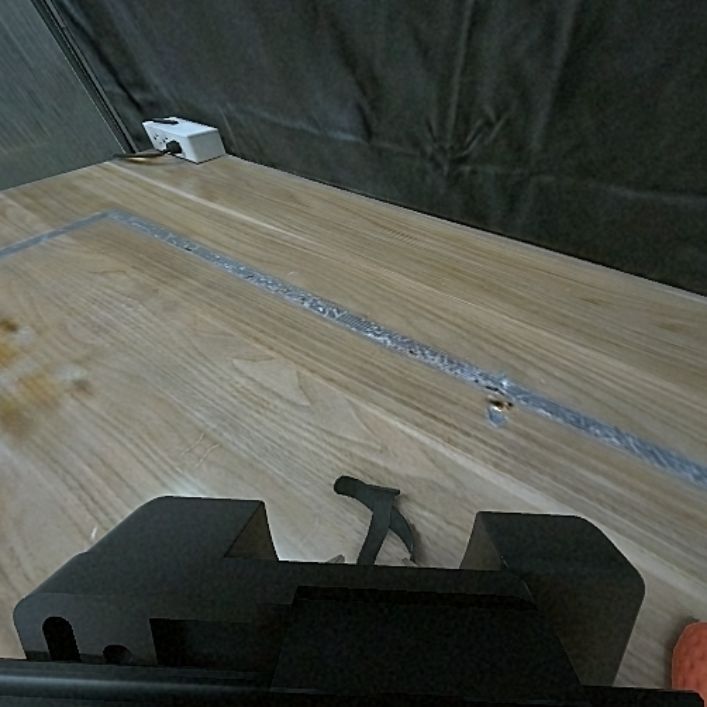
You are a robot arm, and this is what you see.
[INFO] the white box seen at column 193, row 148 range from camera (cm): 59
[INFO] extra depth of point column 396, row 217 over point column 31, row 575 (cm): 25
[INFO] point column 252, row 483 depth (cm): 21
